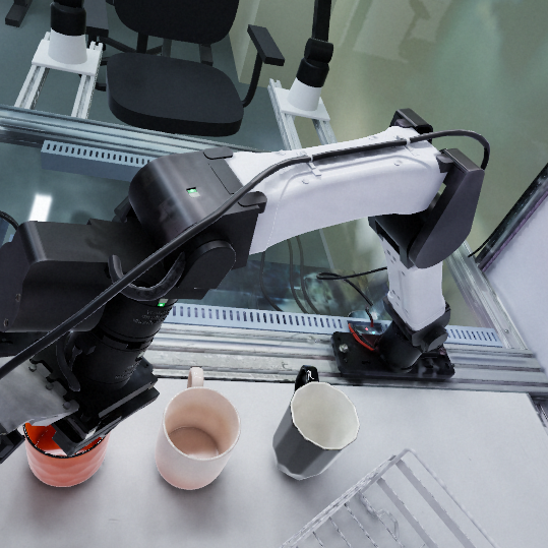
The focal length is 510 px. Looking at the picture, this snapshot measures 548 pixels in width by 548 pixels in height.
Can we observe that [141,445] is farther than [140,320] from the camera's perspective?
Yes

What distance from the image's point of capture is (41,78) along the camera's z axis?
111.3 centimetres

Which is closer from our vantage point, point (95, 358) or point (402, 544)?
point (95, 358)

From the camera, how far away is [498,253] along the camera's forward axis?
1.033 metres

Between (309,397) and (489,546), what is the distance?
11.91 inches

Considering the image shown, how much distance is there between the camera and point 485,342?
3.028ft

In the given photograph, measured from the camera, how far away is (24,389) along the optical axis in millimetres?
348

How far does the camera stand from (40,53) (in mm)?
1170

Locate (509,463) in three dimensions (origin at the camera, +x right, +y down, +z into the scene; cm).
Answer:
(34.6, 27.7, 75.9)

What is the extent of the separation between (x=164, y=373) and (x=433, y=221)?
421 mm

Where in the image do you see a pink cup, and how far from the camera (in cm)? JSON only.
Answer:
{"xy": [179, 455], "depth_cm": 53.2}

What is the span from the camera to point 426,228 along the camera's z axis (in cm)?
44.8

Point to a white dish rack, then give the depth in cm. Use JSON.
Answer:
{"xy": [427, 497], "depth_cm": 56.2}

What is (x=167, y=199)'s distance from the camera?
317 mm

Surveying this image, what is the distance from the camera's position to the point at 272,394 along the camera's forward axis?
2.361 ft

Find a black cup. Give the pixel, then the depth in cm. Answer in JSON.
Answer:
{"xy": [332, 421], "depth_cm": 64.1}

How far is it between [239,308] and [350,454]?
272 mm

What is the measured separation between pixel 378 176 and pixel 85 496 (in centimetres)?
46.3

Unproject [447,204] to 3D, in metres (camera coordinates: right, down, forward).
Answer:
(0.143, -0.057, 0.421)
